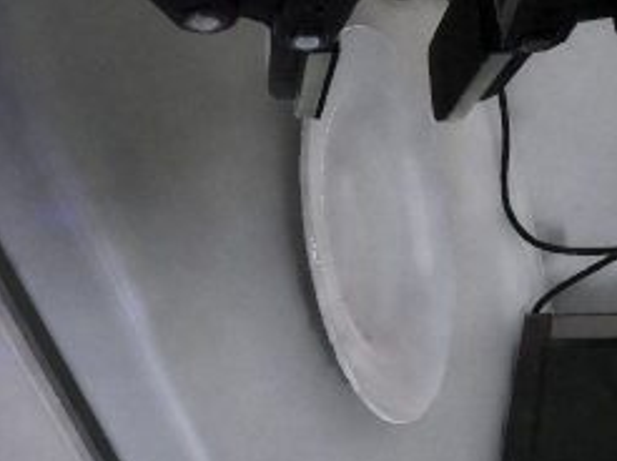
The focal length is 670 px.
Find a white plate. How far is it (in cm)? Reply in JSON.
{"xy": [379, 191], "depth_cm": 34.9}
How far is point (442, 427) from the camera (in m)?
0.402
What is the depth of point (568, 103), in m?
0.672
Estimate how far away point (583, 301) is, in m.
0.766
